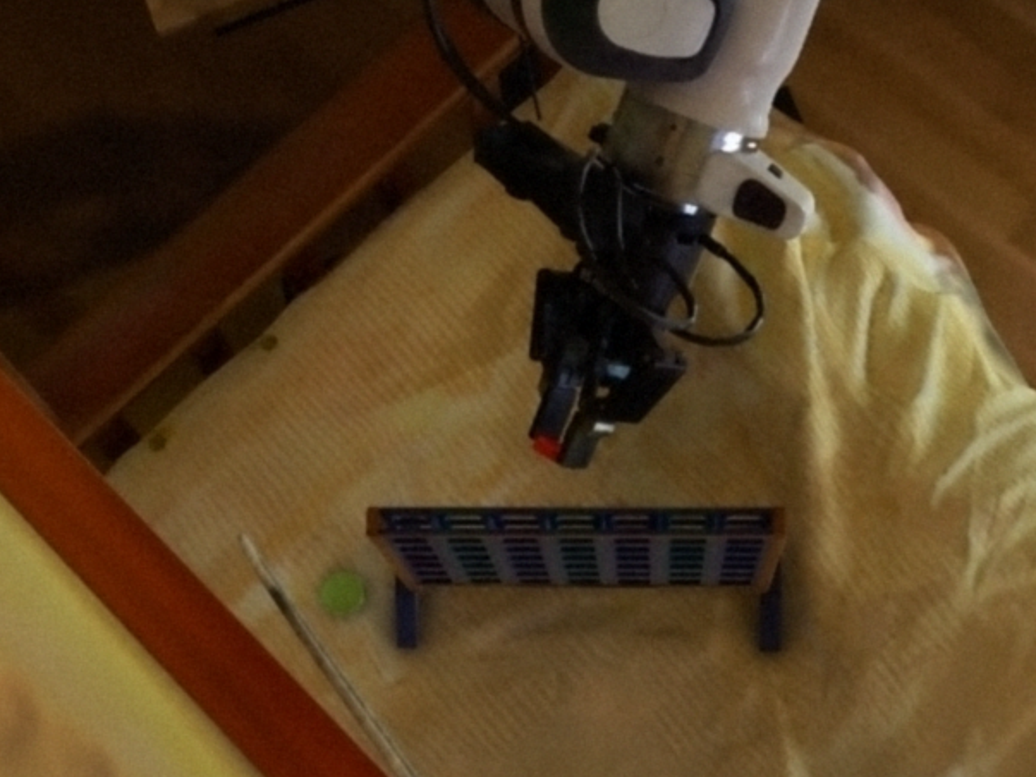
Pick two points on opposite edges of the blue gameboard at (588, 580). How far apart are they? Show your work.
Physical span ≈ 26.9 cm
Opposite edges: (395, 580), (781, 580)
Apparent span = 781 - 395 = 386 px
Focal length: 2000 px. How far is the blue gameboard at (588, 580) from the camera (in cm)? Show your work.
Depth = focal length * physical span / apparent span = 2000 * 26.9 / 386 = 139.4 cm
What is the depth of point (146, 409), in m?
2.429
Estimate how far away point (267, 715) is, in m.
0.442
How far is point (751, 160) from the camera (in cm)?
116.1
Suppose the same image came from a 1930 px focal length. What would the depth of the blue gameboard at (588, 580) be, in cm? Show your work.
Depth = focal length * physical span / apparent span = 1930 * 26.9 / 386 = 134.5 cm
